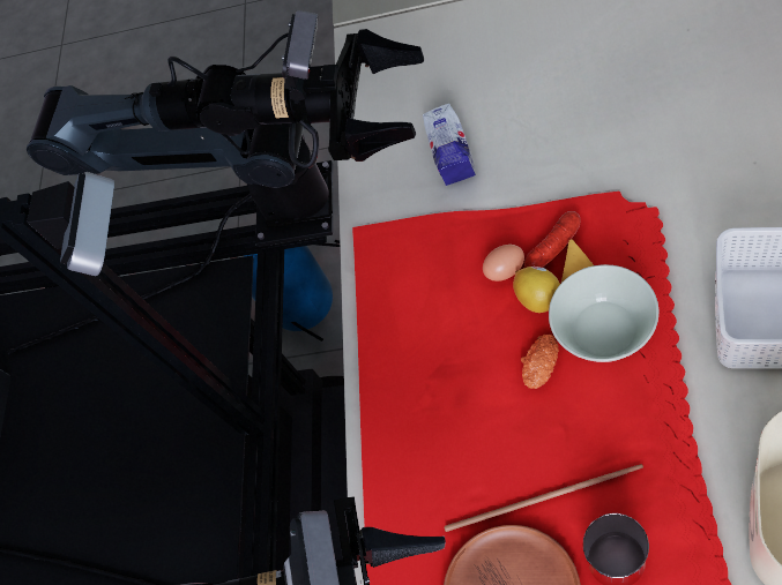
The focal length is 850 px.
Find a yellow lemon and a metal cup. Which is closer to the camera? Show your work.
Yellow lemon: pixel (544, 286), depth ≈ 104.2 cm
Metal cup: pixel (618, 564), depth ≈ 93.9 cm
Comparison: 93.9 < 104.2
Closer to the camera: metal cup
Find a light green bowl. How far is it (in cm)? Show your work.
Position in the image: (591, 309)
Opposite edges: (548, 313), (658, 313)
Span in pixels = 658 - 548 = 110 px
Physical span ≈ 12.8 cm
Distance = focal length · physical span / span in pixels = 850 · 12.8 / 110 = 98.9 cm
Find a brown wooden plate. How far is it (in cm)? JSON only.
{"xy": [513, 580], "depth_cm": 94.9}
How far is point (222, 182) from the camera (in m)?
2.276
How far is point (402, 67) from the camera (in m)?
1.306
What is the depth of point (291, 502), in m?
1.594
